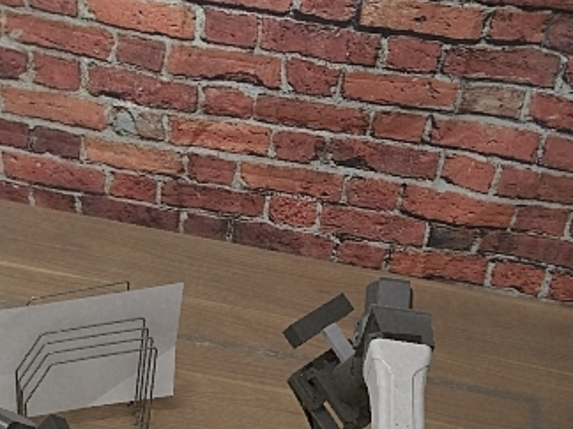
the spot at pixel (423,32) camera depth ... 5.5 feet
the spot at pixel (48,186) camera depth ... 6.4 feet
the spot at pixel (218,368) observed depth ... 5.6 feet
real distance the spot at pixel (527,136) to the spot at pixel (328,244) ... 1.3 feet
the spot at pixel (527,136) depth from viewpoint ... 5.8 feet
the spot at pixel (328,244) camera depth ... 6.4 feet
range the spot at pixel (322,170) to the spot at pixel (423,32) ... 1.0 feet
